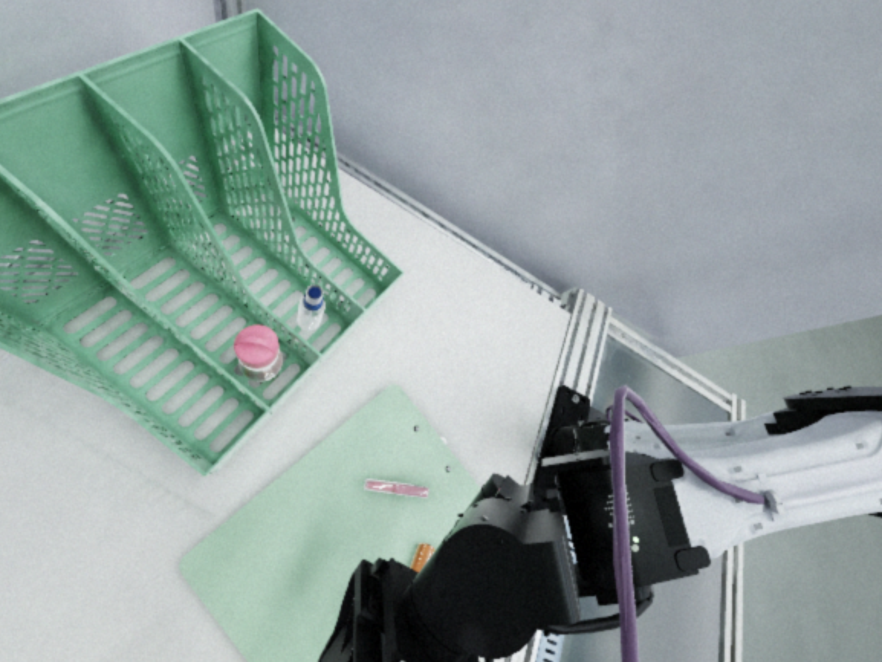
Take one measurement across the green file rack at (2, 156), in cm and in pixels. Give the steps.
Actual span ≈ 38.2 cm
Edge pixels: (65, 76), (206, 475)
Span in the image = sqrt((206 - 65)^2 + (475 - 76)^2) = 423 px
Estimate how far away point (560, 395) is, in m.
0.671
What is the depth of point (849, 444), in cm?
25.4
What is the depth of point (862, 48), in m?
0.351
